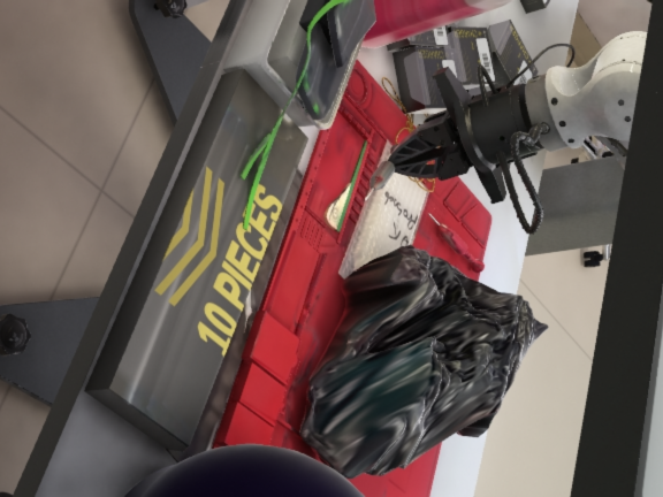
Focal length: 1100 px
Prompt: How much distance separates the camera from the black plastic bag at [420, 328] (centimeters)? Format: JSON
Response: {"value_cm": 113.6}

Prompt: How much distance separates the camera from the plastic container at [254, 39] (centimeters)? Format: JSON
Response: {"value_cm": 105.3}

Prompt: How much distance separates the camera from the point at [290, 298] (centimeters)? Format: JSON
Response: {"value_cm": 109.0}

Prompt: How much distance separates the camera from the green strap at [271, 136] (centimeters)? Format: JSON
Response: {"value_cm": 103.1}

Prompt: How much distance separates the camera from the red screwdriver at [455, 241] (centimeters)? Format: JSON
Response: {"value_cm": 131.4}

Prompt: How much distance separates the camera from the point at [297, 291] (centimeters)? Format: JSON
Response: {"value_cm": 110.0}

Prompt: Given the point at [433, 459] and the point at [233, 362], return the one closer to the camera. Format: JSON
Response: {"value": "point at [233, 362]"}

